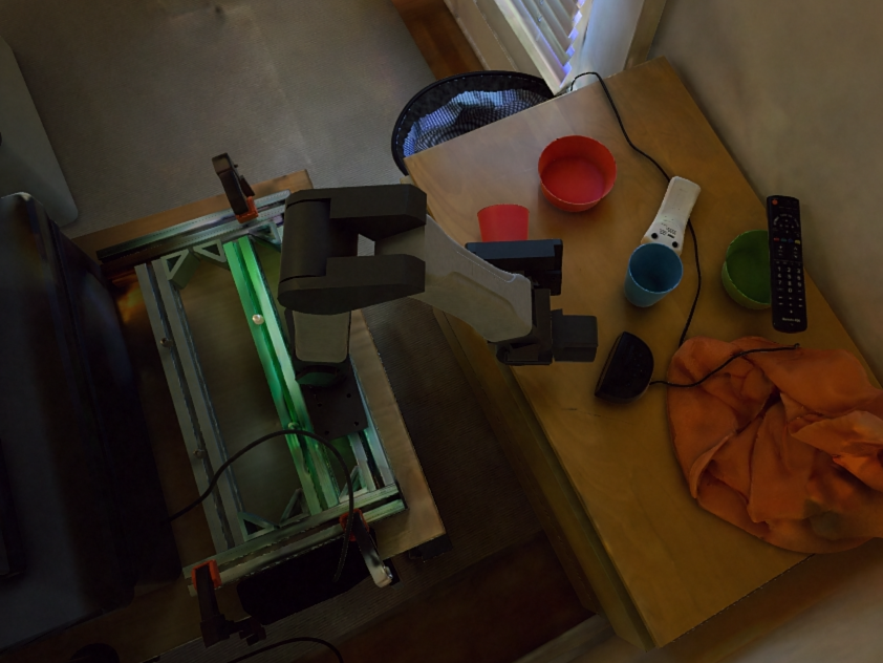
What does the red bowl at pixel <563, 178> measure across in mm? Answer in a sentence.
The red bowl at pixel <563, 178> has a width of 121 millimetres.
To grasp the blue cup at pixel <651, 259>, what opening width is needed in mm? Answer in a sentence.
The blue cup at pixel <651, 259> is roughly 98 millimetres across.
